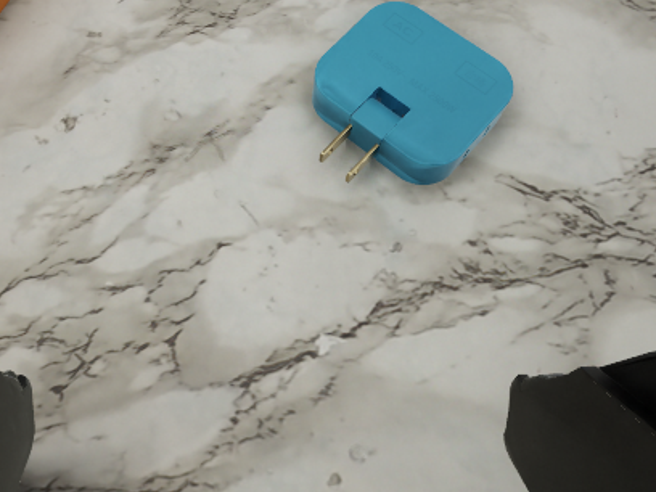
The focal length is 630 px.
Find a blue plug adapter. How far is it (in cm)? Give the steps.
Position in the image: (415, 94)
Edge pixels: (329, 50), (467, 155)
Span in the image = √((467 − 329)² + (155 − 50)²) = 173 px
Real span ≈ 6.6 cm
Distance from the camera = focal length × real span ÷ span in the image = 630 × 6.6 ÷ 173 = 24.0 cm
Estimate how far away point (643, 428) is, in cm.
7.6
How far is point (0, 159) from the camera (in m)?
0.250
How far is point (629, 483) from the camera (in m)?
0.079
